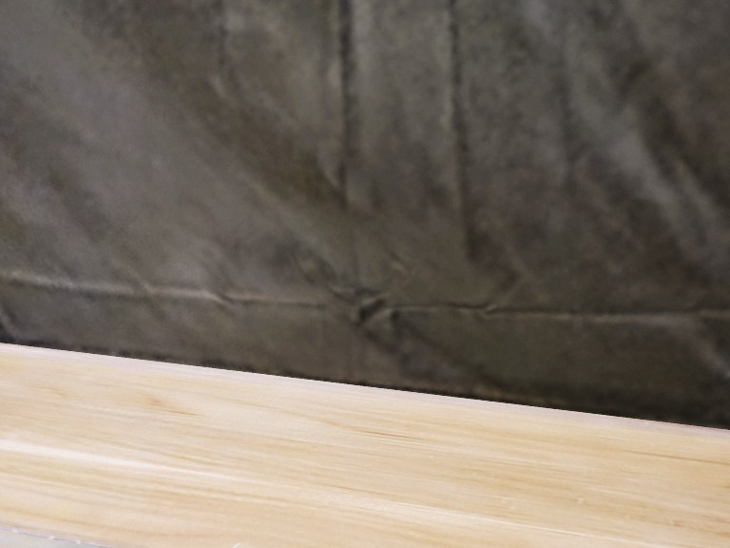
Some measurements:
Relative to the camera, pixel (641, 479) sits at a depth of 0.527 metres.
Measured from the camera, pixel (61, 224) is 0.703 metres away.
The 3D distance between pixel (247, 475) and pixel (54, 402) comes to 0.220 metres.
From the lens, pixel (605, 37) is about 0.563 metres away.
